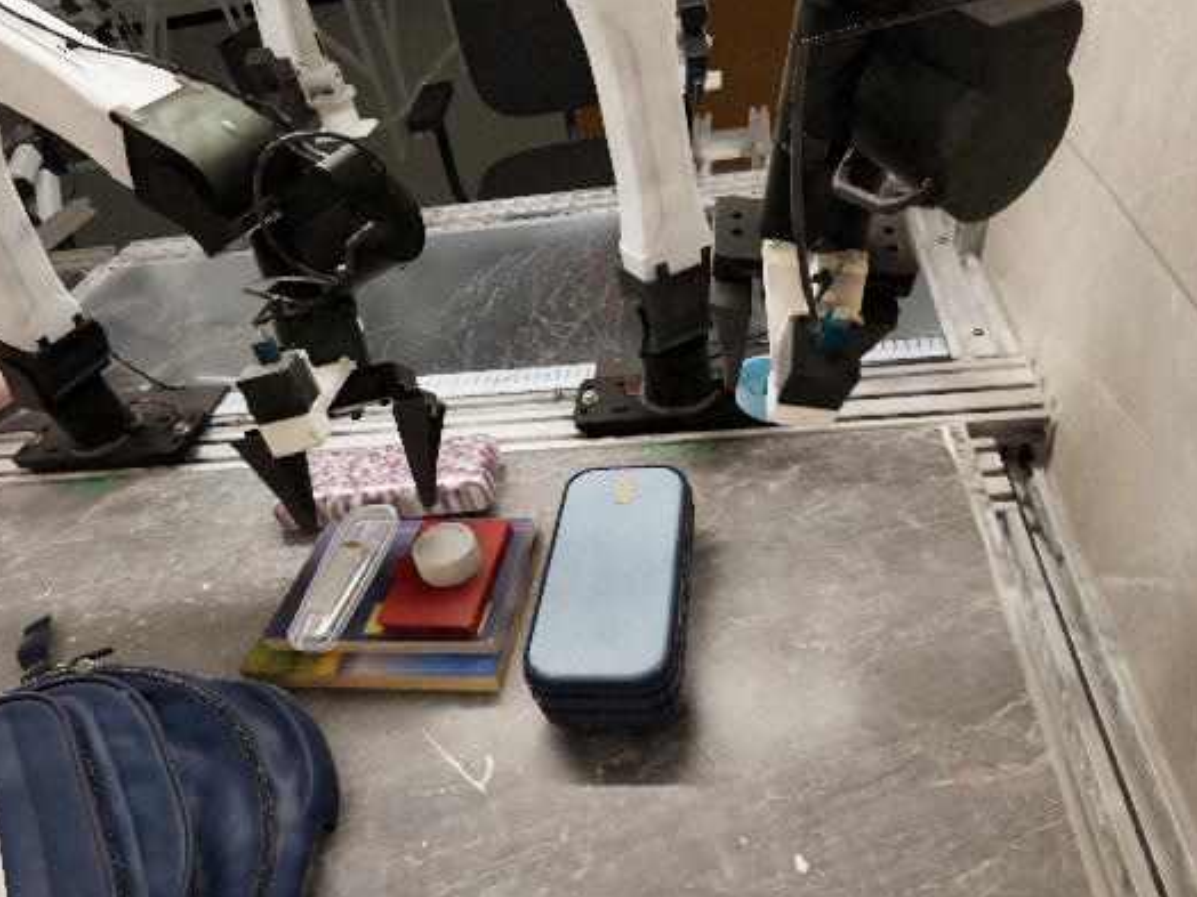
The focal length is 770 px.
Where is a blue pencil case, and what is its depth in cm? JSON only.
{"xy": [572, 653], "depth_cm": 48.1}
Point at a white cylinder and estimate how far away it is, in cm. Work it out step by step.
Pixel: (458, 562)
Opposite edges: (418, 568), (474, 540)
Size in the image = √((474 - 418)² + (568 - 540)²) = 63 px
Actual size ≈ 4.4 cm
Depth = focal length × actual size / size in the image = 770 × 4.4 / 63 = 53.8 cm
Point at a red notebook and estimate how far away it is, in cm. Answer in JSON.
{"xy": [442, 608], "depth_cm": 54.7}
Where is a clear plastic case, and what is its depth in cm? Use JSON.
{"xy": [378, 530], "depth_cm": 60.9}
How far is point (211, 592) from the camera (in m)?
0.65
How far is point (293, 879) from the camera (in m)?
0.44
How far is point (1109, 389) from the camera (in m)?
0.56
